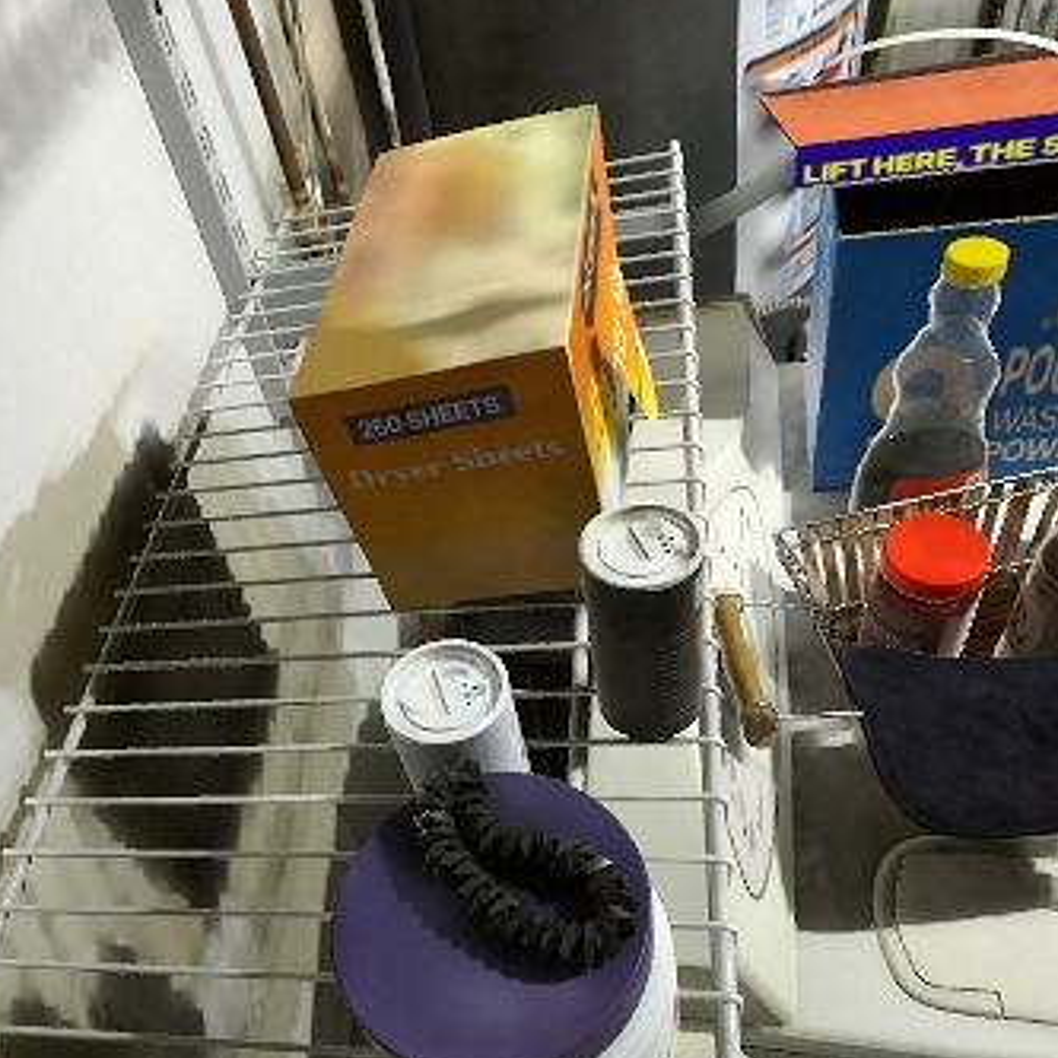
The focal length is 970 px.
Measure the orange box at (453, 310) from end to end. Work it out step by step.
Actual size: about 21.2 cm
Edge pixels: (419, 143), (511, 593)
Size in pixels = sqrt((511 - 419)^2 + (593 - 143)^2) = 459 px
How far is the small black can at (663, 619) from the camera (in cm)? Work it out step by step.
Actual size: about 4.0 cm
Edge pixels: (587, 619), (705, 619)
Size in pixels = 705 - 587 = 118 px
Distance = focal length * actual size / size in pixels = 970 * 4.0 / 118 = 32.9 cm
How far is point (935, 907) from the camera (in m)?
0.61
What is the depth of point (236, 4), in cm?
66.7
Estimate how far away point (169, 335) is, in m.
0.63
